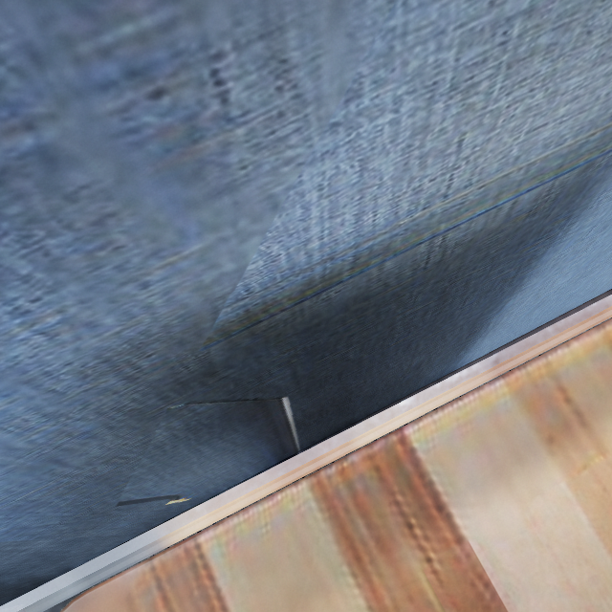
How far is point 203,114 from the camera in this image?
122mm

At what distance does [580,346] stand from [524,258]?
198 mm

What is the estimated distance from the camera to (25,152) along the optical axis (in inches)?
4.29

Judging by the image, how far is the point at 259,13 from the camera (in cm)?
10.7

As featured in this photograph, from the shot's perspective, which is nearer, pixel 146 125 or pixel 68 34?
pixel 68 34

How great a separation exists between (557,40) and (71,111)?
0.12 metres

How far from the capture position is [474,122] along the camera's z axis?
0.18m

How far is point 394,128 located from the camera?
162 mm

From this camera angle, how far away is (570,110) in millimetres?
206

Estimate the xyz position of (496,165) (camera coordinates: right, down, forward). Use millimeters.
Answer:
(66, -48, 219)

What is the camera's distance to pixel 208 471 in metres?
0.50

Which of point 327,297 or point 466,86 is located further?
point 327,297

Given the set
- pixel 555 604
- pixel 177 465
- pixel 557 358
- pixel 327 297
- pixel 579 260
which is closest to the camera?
pixel 555 604

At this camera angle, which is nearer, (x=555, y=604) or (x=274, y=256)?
(x=555, y=604)

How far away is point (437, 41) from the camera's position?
13.8 cm

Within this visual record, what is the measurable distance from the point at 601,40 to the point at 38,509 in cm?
33.5

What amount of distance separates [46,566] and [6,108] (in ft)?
1.75

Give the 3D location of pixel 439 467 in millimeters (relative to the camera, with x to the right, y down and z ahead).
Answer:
(36, 43, 170)

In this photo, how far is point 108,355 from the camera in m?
0.20

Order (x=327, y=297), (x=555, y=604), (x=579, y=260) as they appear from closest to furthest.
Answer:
(x=555, y=604) → (x=327, y=297) → (x=579, y=260)

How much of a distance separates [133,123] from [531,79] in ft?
0.37

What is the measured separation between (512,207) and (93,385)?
0.596ft

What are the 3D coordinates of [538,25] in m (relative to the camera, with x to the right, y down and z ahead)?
(0.055, -0.067, 0.152)
